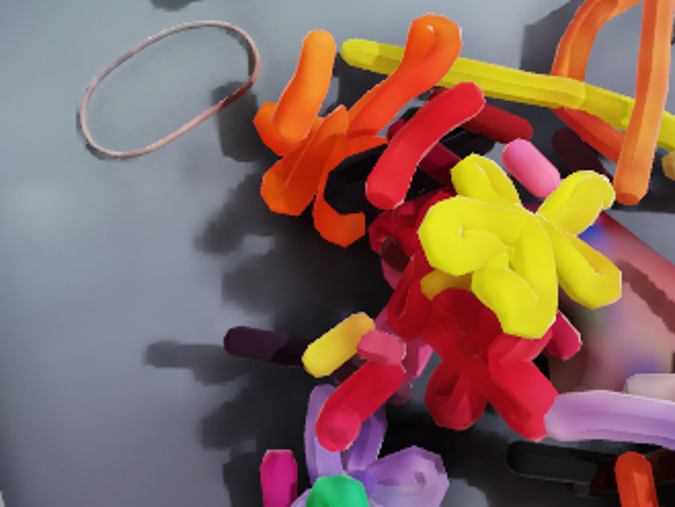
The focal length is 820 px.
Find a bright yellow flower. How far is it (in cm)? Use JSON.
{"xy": [513, 255], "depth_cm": 13.9}
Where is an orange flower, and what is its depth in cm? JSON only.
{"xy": [341, 130], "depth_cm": 18.3}
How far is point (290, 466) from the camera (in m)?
0.17
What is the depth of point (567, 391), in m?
0.17
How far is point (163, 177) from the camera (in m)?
0.20
